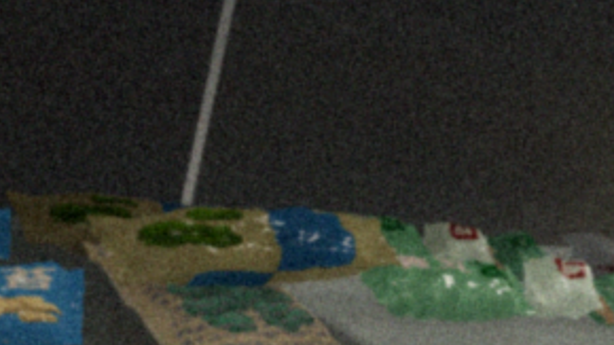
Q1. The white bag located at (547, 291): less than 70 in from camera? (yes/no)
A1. Yes

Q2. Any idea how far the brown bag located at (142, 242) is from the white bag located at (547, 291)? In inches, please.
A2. 16.7 in

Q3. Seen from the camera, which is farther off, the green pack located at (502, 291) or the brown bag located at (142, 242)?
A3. The green pack

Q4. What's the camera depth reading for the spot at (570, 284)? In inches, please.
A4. 30.8 in

